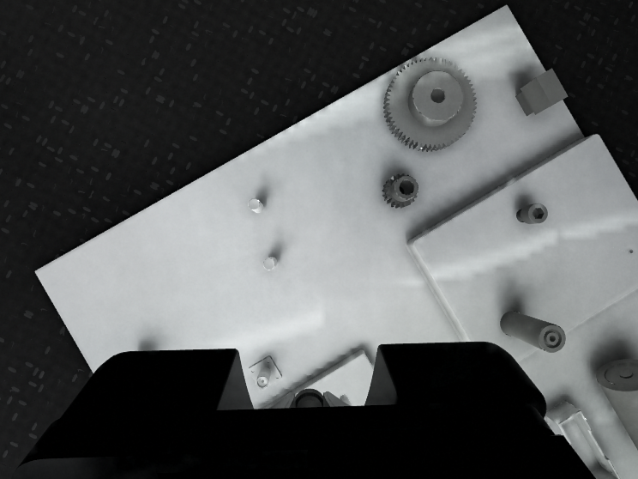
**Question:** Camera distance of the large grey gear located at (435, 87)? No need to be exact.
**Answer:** ~0.21m

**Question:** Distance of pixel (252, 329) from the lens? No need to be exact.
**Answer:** ~0.23m

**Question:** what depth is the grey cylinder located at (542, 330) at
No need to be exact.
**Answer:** ~0.18m

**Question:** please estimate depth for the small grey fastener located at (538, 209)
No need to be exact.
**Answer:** ~0.21m

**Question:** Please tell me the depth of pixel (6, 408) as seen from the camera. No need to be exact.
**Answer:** ~0.22m

